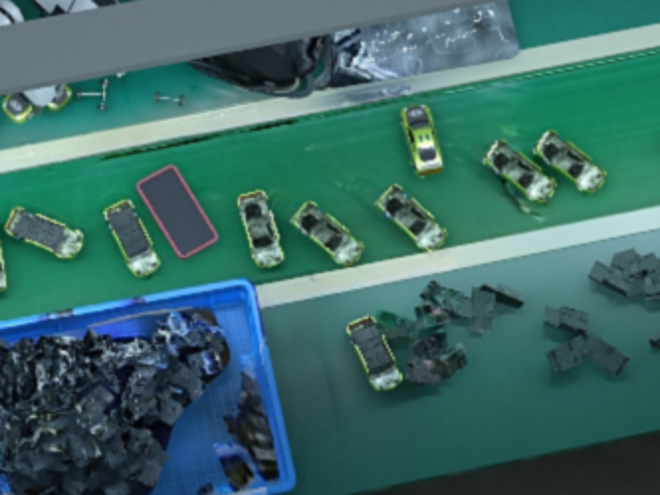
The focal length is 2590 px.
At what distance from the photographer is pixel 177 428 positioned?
457.7 cm

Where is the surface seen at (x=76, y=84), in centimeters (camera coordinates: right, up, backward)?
(-46.7, 30.1, -477.1)

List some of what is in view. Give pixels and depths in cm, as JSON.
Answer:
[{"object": "green car shell", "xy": [405, 206], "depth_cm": 473.9}, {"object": "blue crate", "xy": [209, 468], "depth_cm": 455.8}]

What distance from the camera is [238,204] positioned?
4681 millimetres

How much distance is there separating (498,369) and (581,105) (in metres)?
0.54

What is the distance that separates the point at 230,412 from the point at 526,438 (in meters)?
0.53

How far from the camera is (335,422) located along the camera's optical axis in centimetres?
460.6

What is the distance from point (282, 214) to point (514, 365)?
0.50 metres

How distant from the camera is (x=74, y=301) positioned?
464.8 cm

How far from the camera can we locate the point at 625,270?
4.71 meters

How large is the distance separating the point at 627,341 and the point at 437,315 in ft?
1.14

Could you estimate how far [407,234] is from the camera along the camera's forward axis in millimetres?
4713

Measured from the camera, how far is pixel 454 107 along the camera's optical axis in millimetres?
4820

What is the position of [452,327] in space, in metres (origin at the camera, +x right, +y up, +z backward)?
(0.221, -0.145, -4.677)

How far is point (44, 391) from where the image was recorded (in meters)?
4.44
